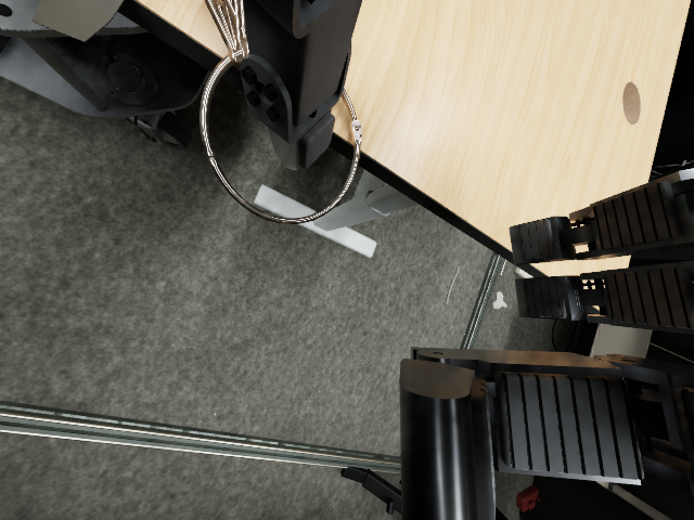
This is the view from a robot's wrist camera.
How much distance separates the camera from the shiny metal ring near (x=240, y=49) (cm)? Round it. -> About 11 cm.
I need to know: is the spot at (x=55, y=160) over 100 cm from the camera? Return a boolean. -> False
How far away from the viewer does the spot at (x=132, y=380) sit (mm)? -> Depth: 626 mm.
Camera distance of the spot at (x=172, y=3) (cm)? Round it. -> Somewhere near 10 cm.
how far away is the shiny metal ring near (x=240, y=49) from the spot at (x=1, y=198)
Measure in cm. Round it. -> It comes to 84 cm.
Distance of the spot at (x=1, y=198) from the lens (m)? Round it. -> I'd say 0.52 m.
